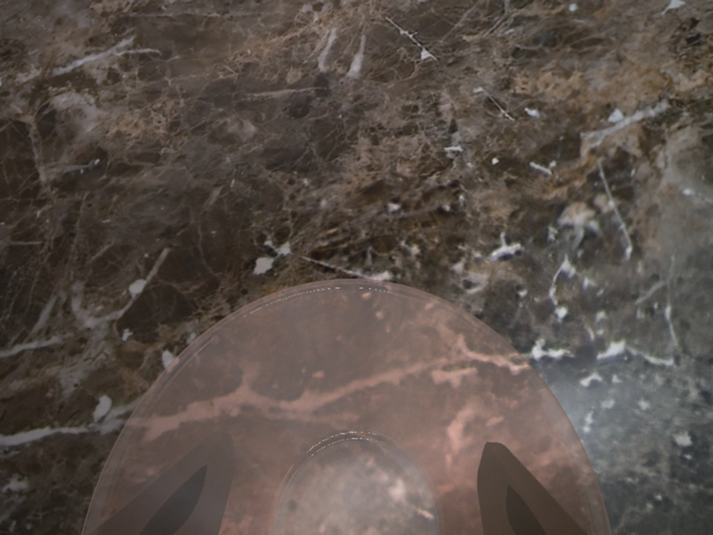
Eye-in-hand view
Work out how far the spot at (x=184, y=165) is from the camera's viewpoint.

6.8 inches.

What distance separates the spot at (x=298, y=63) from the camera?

6.9 inches.

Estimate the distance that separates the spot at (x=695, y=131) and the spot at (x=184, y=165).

9.5 inches.

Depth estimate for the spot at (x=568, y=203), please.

6.2 inches.

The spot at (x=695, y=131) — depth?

6.1 inches.

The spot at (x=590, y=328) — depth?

5.9 inches.

